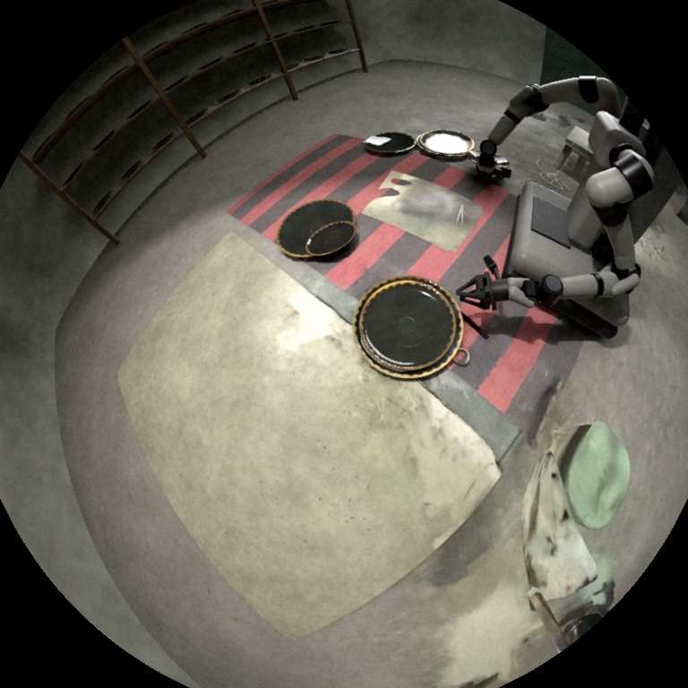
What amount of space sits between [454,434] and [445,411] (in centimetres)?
7.1

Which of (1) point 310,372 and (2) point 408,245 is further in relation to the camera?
(2) point 408,245

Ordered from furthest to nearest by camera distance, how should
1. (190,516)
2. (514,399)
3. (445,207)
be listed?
(445,207) > (190,516) > (514,399)

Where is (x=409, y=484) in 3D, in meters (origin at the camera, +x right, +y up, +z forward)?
(0.185, -0.393, 0.640)

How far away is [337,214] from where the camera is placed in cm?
101.7

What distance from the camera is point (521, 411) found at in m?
0.632

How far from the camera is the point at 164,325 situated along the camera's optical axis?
106.1 cm

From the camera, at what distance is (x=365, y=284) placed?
0.886 m

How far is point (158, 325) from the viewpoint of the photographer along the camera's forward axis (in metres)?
1.075

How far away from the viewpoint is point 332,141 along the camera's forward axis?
131.8 centimetres

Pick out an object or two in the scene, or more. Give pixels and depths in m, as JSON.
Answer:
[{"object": "beige floor mat", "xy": [253, 362], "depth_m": 0.876}, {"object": "black plate", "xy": [365, 354], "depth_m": 0.774}, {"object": "gold rimmed plate", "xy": [420, 331], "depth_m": 0.775}, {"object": "pale green cylinder", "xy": [589, 476], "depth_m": 0.410}, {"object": "off-white sack", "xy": [560, 542], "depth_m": 0.374}]

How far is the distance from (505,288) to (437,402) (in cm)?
36.8

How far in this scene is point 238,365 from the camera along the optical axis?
0.886 meters

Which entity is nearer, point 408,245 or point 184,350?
point 408,245

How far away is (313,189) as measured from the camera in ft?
3.761

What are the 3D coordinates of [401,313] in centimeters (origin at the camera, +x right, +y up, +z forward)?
(18.4, 9.8, 80.9)

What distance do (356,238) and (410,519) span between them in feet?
3.250

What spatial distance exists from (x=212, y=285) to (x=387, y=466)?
1022mm
